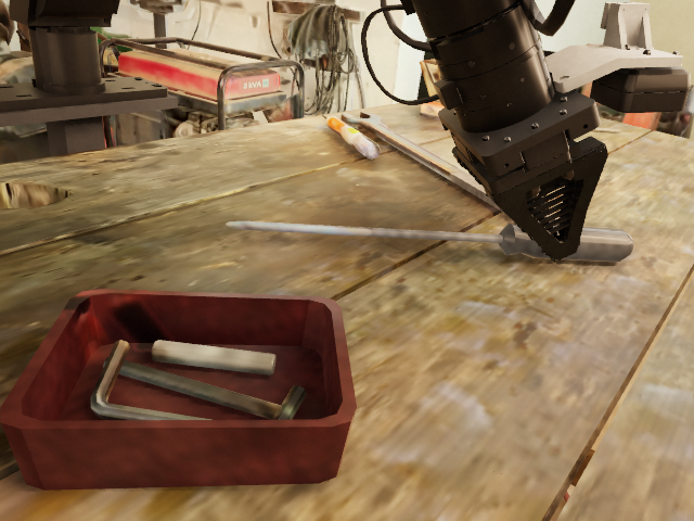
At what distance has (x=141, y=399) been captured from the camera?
0.707 feet

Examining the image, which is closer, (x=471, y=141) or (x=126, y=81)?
(x=471, y=141)

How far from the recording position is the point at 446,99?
30.7 centimetres

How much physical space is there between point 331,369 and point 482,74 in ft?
0.579

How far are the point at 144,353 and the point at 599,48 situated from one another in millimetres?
299

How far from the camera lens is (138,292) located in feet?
0.780

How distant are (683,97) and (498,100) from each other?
0.352 feet

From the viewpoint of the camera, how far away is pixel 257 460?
0.184m

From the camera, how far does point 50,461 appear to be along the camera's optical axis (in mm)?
175

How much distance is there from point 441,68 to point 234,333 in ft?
0.599

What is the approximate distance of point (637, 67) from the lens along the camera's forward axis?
30.4 centimetres

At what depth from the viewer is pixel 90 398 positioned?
0.681ft

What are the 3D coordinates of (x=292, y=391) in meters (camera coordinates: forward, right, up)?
(0.219, -0.021, -0.051)

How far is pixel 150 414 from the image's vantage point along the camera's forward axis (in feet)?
0.657

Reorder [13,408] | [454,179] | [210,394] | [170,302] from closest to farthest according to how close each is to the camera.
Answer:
[13,408]
[210,394]
[170,302]
[454,179]

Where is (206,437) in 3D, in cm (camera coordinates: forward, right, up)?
(17.6, -4.4, -5.6)

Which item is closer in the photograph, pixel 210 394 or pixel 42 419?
pixel 42 419
